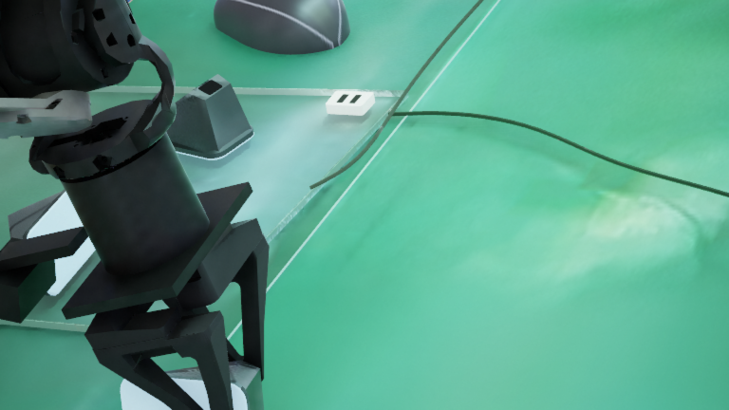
which nearer the spot at (147, 405) vs the spot at (230, 93)	The spot at (147, 405)
the spot at (127, 35) camera depth	103.1 cm
farthest of the spot at (232, 140) and the spot at (224, 195)	The spot at (232, 140)
measured depth of the spot at (28, 258)	110.7 cm
range the spot at (232, 140) to the spot at (230, 93)	3.1 cm
